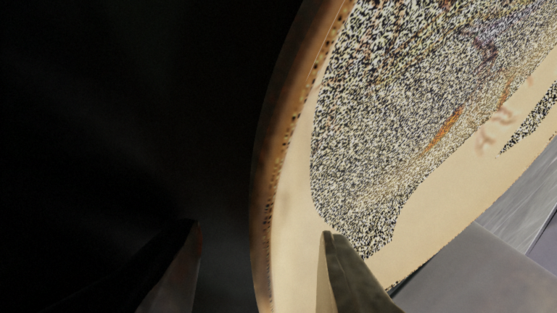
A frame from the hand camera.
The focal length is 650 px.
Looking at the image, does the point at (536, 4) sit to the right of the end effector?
Yes.
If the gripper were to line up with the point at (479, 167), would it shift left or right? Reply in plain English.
Right, as far as I can tell.
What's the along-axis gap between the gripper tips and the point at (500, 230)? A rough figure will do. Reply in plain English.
Looks like 0.23m.
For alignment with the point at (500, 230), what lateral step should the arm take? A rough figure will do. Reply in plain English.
Probably 0.17m to the right.
